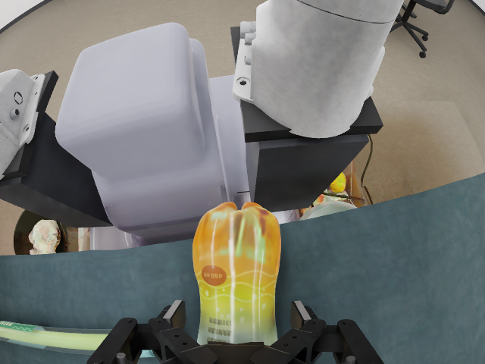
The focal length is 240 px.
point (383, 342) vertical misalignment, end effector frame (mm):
65 down
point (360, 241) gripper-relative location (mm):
126 to the right, 47 up and 44 forward
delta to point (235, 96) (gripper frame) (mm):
5 to the left, 211 up and 72 forward
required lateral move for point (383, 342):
right
